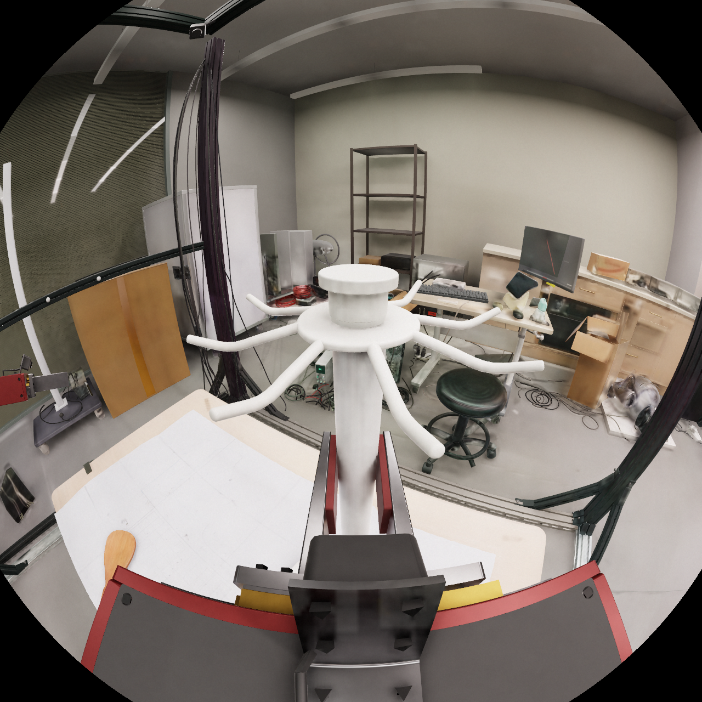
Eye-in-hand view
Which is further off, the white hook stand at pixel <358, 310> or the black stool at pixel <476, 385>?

the black stool

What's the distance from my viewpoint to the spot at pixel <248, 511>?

44.5 centimetres

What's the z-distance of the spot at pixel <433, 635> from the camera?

4.5 centimetres

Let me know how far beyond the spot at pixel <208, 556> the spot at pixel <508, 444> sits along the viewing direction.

100.5 centimetres

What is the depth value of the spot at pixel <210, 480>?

49.8 centimetres

